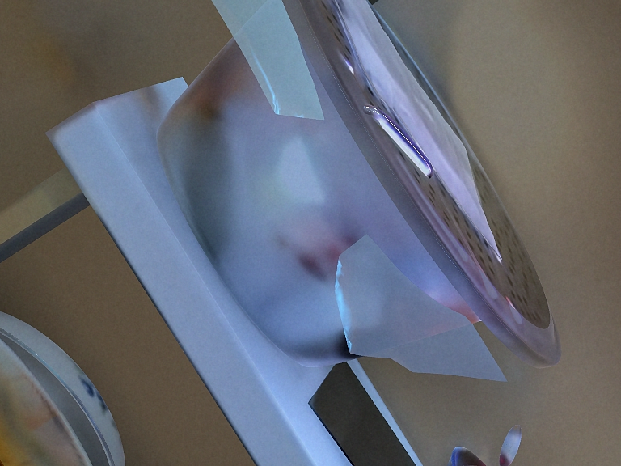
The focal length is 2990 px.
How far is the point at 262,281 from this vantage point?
201.8cm

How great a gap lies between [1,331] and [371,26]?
33.3 centimetres

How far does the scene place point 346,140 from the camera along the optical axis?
1.970 metres

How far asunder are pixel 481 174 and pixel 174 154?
27.3 cm

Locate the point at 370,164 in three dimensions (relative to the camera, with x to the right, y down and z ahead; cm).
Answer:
(3.9, -4.4, 191.7)

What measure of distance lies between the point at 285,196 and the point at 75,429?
25.5 cm

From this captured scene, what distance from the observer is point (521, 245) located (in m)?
2.190

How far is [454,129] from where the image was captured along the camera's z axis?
2.218m

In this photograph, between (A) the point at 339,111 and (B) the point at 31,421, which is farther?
(B) the point at 31,421

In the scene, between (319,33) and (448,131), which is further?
(448,131)

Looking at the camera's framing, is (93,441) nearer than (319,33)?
No

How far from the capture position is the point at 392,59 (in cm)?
208.5

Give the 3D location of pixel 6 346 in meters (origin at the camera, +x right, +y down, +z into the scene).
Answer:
(-0.212, 0.079, 2.085)

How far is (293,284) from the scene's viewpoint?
2.015 m

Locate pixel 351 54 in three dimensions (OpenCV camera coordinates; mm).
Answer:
(27, -119, 1989)

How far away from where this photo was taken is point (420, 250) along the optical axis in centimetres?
198.6

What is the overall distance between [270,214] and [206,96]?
0.103 m

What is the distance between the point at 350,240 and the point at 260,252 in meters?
0.064

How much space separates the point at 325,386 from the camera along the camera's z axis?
6.980ft

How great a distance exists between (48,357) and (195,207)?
5.66 inches

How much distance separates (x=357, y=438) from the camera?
211.9 centimetres
